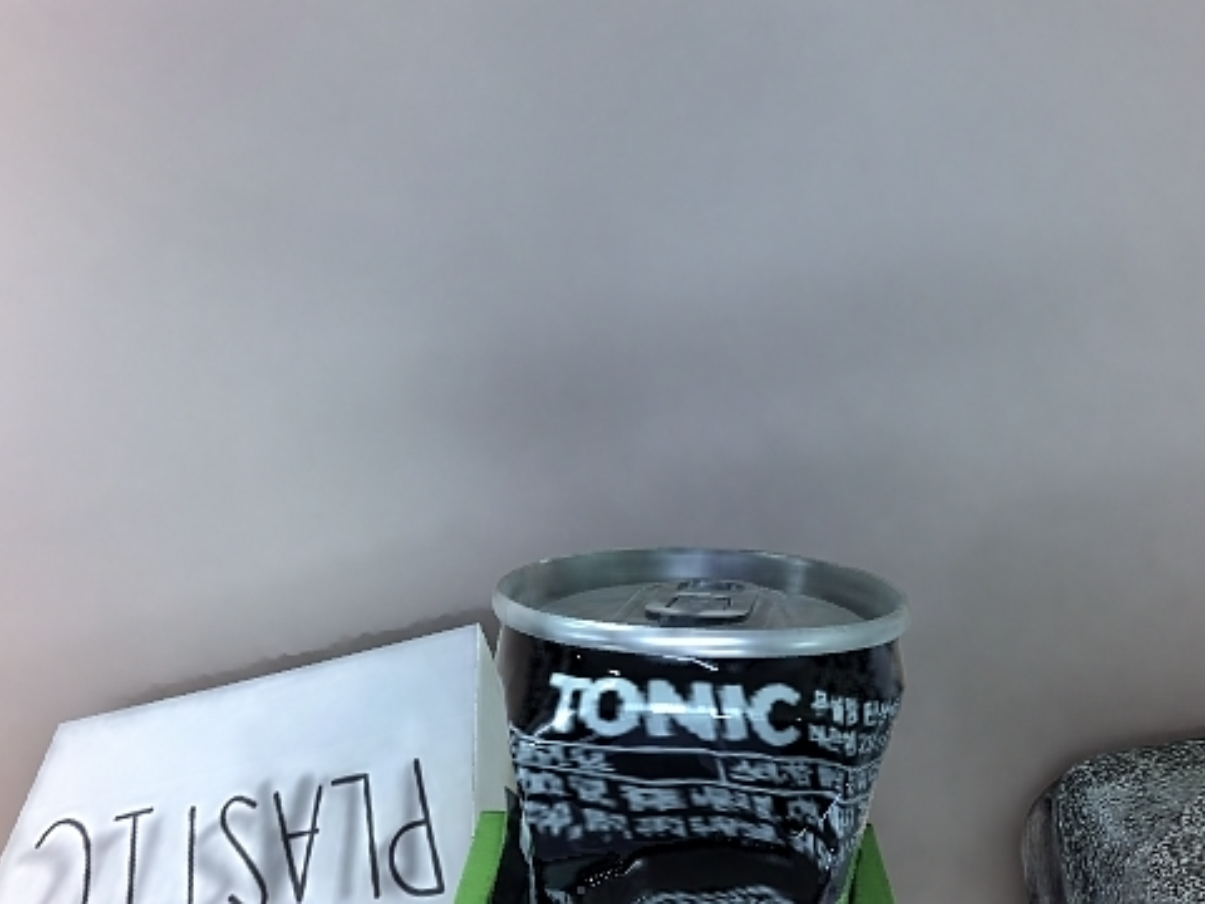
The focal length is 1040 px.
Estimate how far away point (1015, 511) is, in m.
0.29
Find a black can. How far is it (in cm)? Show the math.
Location: (653, 664)
Edges: (507, 725), (895, 725)
Apparent span = 895 - 507 = 388 px
Real span ~ 4.3 cm
Depth = focal length * real span / apparent span = 1040 * 4.3 / 388 = 11.5 cm
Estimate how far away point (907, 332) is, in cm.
29.3
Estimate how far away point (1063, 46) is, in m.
0.29
